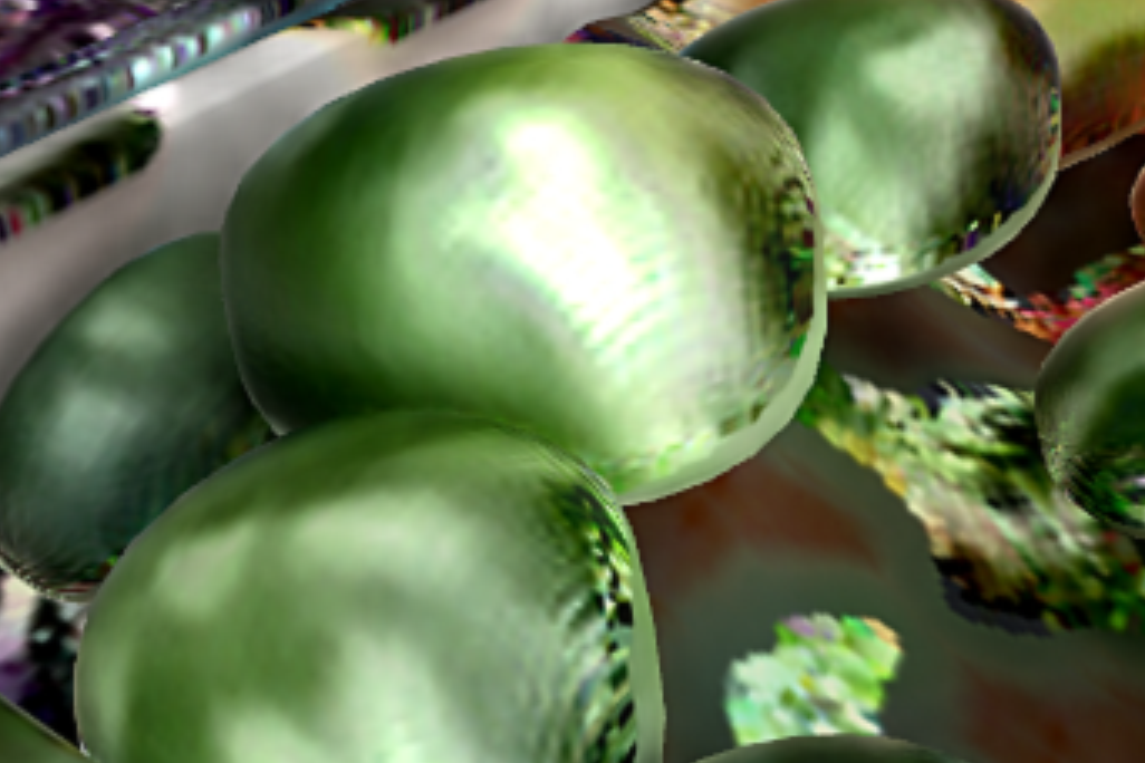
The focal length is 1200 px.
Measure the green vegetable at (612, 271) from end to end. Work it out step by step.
Real size ~ 7.3 cm
Opposite edges: (234, 193), (826, 315)
Size in pixels = sqrt((826 - 234)**2 + (315 - 193)**2) = 604 px
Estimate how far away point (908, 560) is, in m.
0.221
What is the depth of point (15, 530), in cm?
15.5
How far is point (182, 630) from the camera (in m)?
0.113
